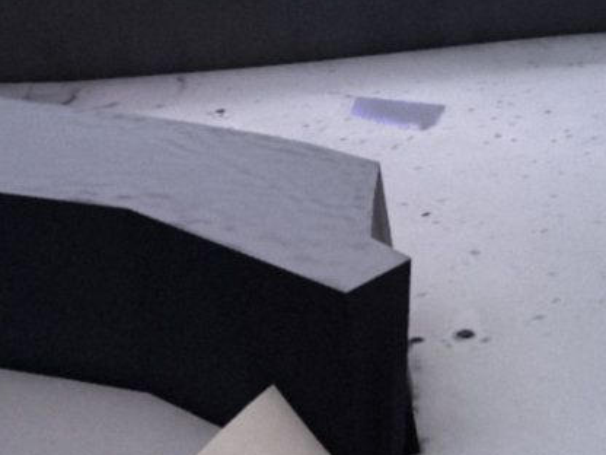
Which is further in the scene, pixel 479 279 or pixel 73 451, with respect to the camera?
pixel 479 279

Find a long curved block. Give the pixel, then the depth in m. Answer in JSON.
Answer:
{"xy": [273, 231], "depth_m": 1.114}

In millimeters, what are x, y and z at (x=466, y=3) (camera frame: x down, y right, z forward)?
(-214, 157, 1731)

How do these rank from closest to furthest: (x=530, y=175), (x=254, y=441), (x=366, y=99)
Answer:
(x=254, y=441)
(x=530, y=175)
(x=366, y=99)

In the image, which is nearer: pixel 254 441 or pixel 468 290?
pixel 254 441

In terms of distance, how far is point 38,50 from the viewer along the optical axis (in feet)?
5.620

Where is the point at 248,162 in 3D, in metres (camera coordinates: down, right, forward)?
(-0.043, -0.037, 1.205)

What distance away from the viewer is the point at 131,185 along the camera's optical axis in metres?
1.183

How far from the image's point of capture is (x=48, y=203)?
1176 mm

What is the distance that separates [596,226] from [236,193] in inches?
14.06

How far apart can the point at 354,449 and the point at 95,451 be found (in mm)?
179

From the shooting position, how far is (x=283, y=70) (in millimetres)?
1722

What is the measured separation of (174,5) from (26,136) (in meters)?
0.461

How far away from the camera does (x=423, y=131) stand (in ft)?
5.170

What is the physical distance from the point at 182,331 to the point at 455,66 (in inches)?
24.61

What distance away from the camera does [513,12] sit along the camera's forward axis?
1.741 m

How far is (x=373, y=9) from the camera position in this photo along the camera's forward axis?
1.720 metres

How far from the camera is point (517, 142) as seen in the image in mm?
1546
